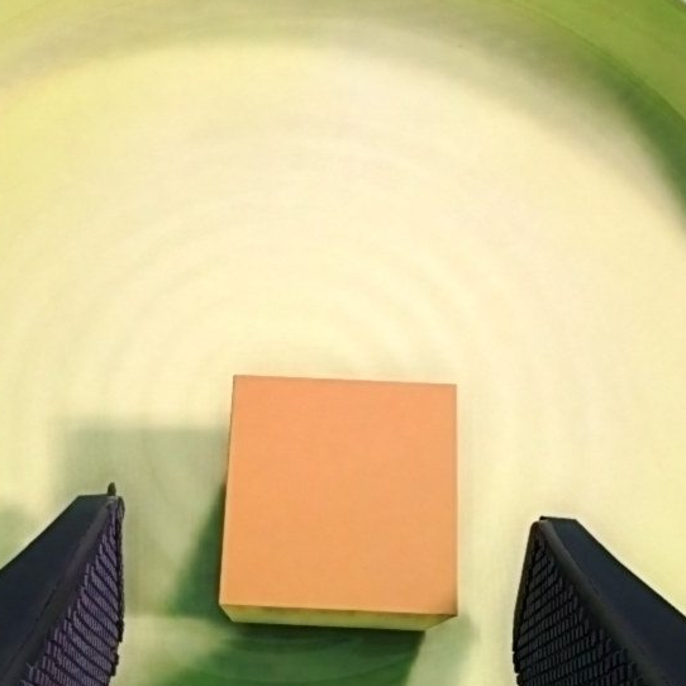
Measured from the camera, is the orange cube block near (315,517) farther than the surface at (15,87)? No.
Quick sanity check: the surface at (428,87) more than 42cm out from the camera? No.
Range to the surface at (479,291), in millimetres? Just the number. 164
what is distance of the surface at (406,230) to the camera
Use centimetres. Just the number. 16.7
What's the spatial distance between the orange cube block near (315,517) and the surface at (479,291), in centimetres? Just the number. 6.0
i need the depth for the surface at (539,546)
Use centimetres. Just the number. 12.2
